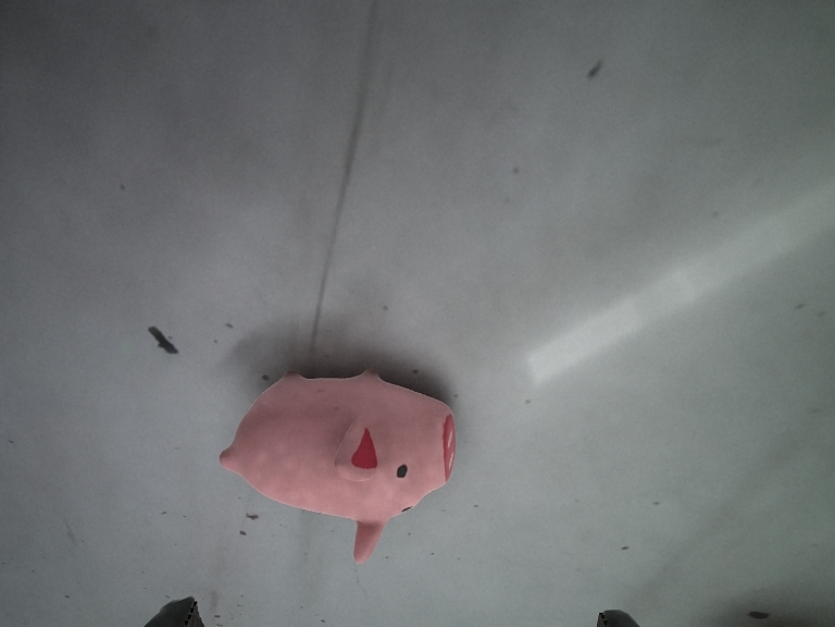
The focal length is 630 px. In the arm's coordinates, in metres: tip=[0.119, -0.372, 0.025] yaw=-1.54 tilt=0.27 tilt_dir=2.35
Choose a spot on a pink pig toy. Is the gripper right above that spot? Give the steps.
Pink pig toy: pixel (347, 439)
Where the gripper would land: (449, 426)
Error right in the image ~ -0.017 m
Error up in the image ~ 0.008 m, after correcting for the viewing angle (in raw pixels, the point is below the landing spot)
Image right, in the arm's axes = (cos(yaw), sin(yaw)) = (cos(-1.54), sin(-1.54)) = (0.031, -1.000)
Image up, in the arm's axes = (-sin(yaw), cos(yaw)) = (1.000, 0.031)
Move = error right * image right + error up * image up = -0.017 * (0.031, -1.000) + 0.008 * (1.000, 0.031) = (0.007, 0.017) m
New position = tip + move = (0.119, -0.372) + (0.007, 0.017) = (0.126, -0.355) m
Length of the move = sqrt(0.007**2 + 0.017**2) = 0.018 m
Lined up (within 0.02 m)? 0.018 < 0.02, so yes
